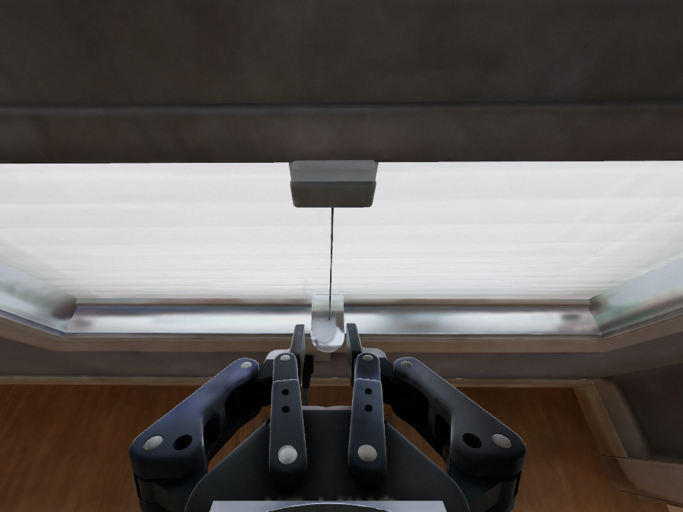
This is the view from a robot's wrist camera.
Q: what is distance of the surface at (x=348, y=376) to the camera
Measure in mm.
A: 722mm
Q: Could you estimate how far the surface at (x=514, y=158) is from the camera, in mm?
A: 130mm
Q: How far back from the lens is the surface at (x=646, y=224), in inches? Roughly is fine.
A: 9in
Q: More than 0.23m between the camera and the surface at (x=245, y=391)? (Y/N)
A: N
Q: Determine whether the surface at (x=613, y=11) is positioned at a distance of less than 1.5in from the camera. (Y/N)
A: N
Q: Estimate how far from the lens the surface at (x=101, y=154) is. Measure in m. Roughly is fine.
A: 0.12m
